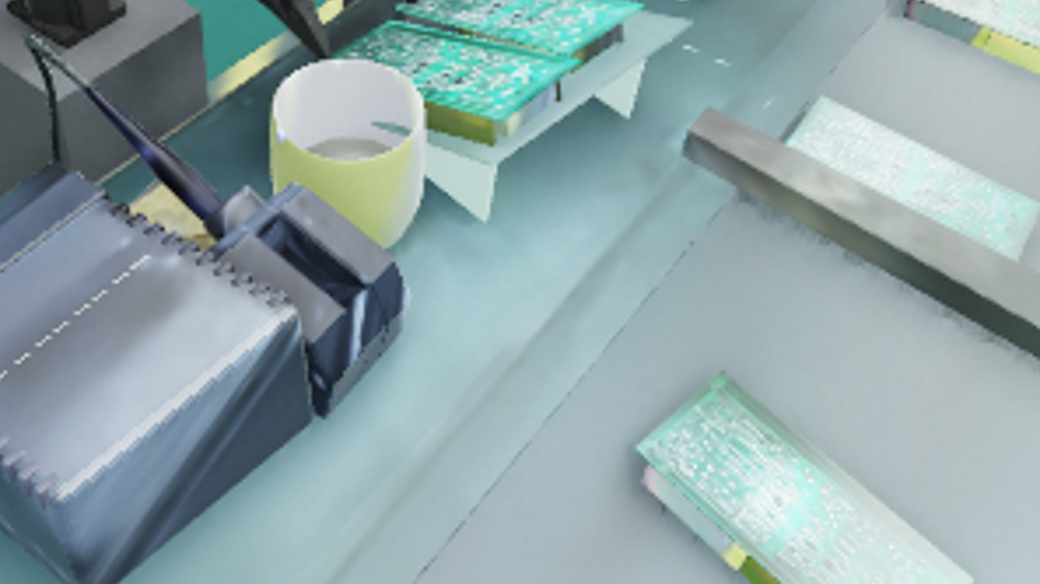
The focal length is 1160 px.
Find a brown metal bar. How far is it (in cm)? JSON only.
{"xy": [1010, 295], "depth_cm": 77.4}
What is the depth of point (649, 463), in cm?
66.4
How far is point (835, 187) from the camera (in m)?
0.826
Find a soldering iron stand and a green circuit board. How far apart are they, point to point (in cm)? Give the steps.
Soldering iron stand: pixel (292, 239), depth ~ 67.2 cm
Green circuit board: pixel (873, 575), depth ~ 63.1 cm
Gap across the image ~ 37.0 cm
Depth gap = 67.2 - 63.1 = 4.1 cm
Distance = sqrt(gap across the image**2 + depth gap**2) = sqrt(37.0**2 + 4.1**2) = 37.2 cm
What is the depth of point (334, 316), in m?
0.637
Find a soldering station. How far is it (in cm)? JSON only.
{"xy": [141, 337], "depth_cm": 57.7}
